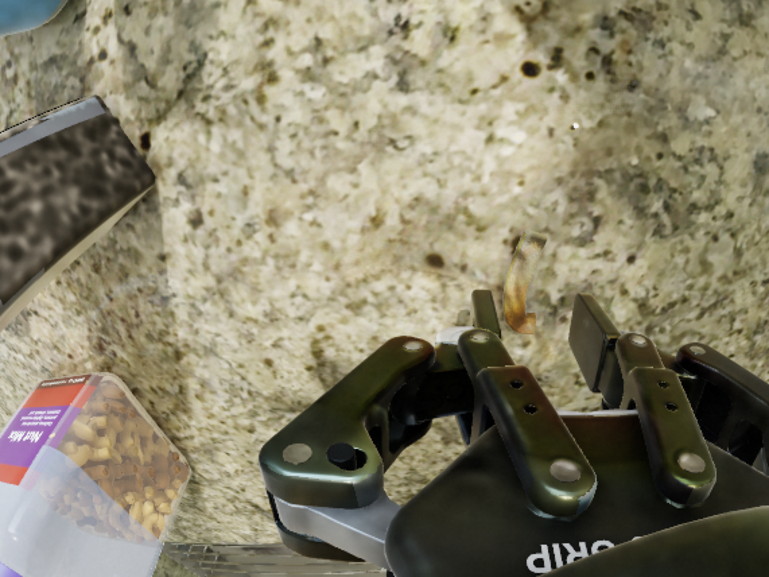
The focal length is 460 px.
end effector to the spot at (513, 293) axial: 2 centimeters
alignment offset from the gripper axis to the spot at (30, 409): Left 30 centimeters; down 8 centimeters
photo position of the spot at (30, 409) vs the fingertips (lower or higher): Lower
